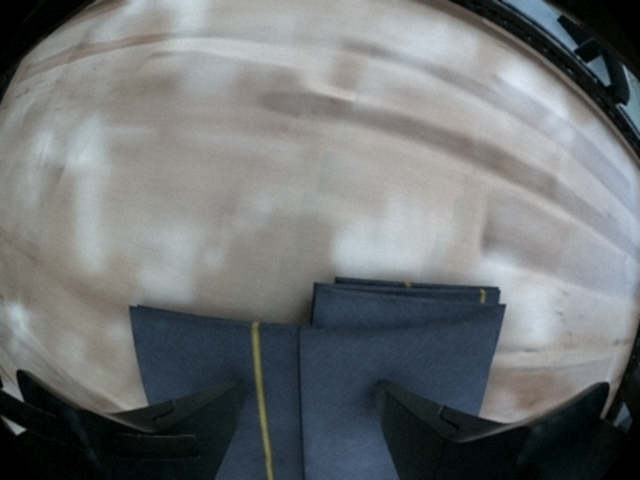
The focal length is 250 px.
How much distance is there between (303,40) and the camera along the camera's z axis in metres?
0.106

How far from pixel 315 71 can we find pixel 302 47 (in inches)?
0.75

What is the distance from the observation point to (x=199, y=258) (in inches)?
4.01

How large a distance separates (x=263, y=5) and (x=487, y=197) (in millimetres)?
171

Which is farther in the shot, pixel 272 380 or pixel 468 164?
pixel 468 164

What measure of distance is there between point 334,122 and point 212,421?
0.123 meters

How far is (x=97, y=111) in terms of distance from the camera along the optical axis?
0.101m

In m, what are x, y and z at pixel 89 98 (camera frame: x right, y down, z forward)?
(-0.154, -0.095, 0.101)

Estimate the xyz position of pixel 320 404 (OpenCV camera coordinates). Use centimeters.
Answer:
(0.0, 6.5, 8.6)

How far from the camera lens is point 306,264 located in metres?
0.103

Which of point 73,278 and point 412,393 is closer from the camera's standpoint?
point 412,393

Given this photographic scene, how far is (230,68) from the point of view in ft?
0.343

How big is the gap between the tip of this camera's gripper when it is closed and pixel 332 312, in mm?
35

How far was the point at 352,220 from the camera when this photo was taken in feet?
0.343

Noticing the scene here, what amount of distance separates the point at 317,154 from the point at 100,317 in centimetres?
14.4

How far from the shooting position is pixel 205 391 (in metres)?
0.066

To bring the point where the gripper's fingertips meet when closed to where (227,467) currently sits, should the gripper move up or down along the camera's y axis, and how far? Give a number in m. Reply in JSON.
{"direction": "down", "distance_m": 0.053}

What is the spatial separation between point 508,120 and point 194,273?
7.38 inches

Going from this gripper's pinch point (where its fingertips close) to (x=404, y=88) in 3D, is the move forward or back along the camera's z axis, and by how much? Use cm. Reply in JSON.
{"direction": "forward", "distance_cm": 2.0}

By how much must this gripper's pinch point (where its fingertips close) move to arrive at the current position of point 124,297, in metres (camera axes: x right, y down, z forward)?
(-0.095, -0.031, 0.012)

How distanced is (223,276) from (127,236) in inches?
2.23

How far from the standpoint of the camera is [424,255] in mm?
105

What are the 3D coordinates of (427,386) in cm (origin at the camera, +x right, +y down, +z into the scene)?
(4.4, 6.1, 8.7)

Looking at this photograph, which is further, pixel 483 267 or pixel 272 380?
pixel 483 267

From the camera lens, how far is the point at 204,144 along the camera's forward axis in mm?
103
